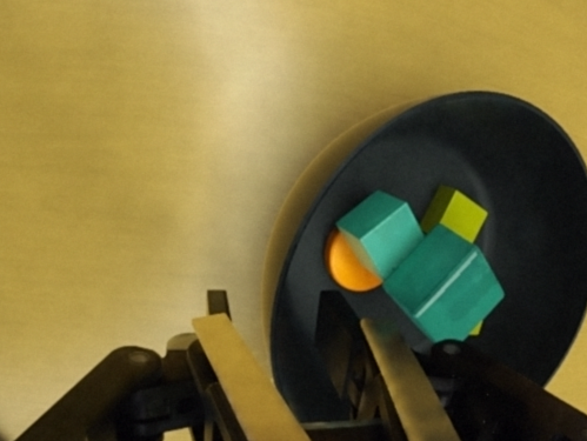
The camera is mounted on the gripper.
Let me know whether the point at 73,366 is farther from the camera than 40 centimetres. Format: JSON
Answer:
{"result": false}
What's the range from the camera to the point at 241,174 (cm)? Round it. Format: JSON
Answer:
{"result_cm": 22}
Which is closer to where the photo was taken from, the point at 298,238 or the teal block near 381,218? Format: JSON
Answer:
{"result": "point at 298,238"}
The point at 107,392 to the point at 408,236, how far (cm)? Round it. Format: JSON
Answer:
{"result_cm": 15}
What distance is the point at 177,189 from the camera at (cm)? Round it. Format: JSON
Answer:
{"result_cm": 21}
